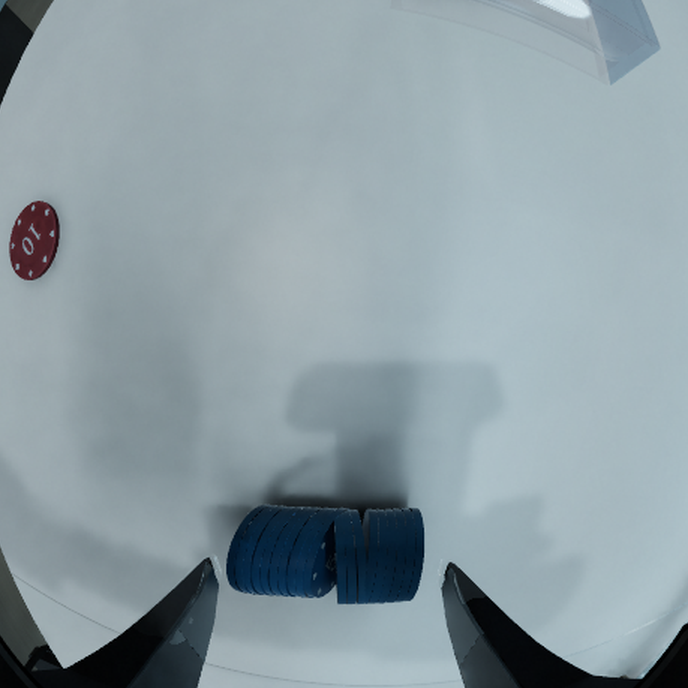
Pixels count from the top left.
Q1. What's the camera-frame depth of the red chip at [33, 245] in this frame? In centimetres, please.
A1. 11.6 centimetres

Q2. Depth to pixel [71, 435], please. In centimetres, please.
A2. 13.1 centimetres

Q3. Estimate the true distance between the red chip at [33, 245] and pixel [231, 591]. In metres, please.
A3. 0.197 metres

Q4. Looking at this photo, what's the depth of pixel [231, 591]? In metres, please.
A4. 0.144 metres

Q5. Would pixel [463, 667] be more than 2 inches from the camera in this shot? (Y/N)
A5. Y

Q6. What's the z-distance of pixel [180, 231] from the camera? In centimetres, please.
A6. 12.1 centimetres

